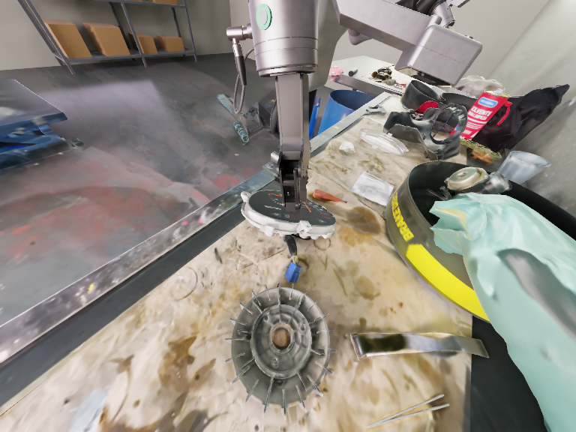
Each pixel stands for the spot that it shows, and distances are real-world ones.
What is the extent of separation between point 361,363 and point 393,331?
0.077 m

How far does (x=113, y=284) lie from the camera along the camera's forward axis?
28.0 cm

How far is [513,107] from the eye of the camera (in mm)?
765

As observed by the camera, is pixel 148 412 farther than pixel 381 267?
No

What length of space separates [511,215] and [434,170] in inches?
14.43

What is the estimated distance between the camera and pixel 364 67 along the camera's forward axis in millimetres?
1526

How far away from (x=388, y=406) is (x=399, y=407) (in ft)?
0.049

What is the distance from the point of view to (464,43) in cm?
12.5

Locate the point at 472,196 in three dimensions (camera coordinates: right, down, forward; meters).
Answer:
(0.228, -0.024, 0.222)

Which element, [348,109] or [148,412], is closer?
[148,412]

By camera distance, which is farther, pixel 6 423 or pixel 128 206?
pixel 128 206

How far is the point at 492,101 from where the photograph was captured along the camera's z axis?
0.694m

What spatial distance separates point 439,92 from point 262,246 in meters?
1.531

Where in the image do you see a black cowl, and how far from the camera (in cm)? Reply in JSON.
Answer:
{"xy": [403, 127], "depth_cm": 68.7}

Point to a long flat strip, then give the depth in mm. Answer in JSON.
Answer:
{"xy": [413, 340], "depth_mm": 287}

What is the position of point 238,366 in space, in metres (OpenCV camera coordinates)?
(-0.059, 0.179, 0.214)

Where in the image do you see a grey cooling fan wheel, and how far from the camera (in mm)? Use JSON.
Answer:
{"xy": [286, 369], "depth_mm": 222}

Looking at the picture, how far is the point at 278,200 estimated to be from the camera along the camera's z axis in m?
0.334

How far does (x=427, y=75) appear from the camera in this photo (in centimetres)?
14.0

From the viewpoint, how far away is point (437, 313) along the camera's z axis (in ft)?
1.048
